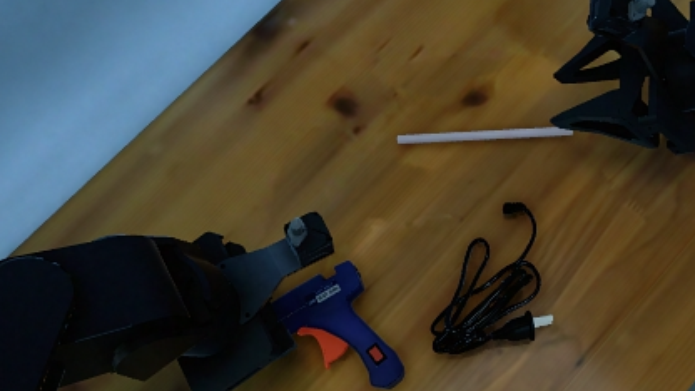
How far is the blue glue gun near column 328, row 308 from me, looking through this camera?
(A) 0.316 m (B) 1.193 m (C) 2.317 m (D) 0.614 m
D
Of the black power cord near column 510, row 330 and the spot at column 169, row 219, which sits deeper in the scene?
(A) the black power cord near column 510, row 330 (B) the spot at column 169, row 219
B
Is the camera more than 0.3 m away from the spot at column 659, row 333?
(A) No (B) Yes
B
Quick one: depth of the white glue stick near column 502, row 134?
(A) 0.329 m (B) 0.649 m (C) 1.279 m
B
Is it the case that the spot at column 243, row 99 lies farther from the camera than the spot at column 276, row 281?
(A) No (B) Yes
B
